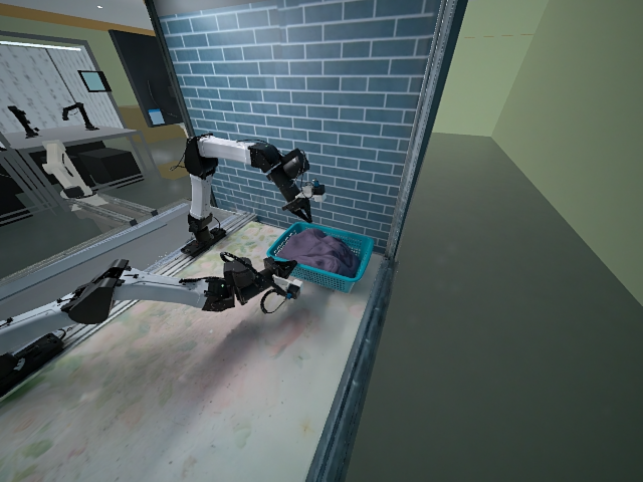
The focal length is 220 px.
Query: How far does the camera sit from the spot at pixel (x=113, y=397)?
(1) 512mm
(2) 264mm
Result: (1)
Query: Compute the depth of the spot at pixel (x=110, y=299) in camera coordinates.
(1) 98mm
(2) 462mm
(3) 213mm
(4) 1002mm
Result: (2)
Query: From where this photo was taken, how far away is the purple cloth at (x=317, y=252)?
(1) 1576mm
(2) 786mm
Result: (2)
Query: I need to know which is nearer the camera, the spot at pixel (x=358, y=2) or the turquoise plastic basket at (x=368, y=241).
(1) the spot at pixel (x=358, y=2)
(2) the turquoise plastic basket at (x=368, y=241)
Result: (1)
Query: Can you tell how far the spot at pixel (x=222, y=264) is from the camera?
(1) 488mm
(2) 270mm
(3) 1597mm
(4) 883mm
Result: (4)
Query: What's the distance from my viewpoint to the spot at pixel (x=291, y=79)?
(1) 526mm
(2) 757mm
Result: (2)
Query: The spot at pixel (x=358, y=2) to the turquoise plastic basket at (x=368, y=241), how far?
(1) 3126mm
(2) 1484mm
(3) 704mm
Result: (3)
